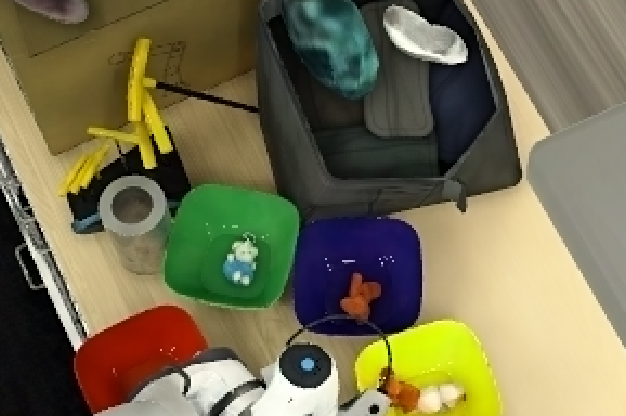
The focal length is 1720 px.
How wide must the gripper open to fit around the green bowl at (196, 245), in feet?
0.6 feet
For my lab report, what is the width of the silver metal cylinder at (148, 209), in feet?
0.3 feet
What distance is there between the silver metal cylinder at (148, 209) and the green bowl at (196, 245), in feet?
0.3 feet
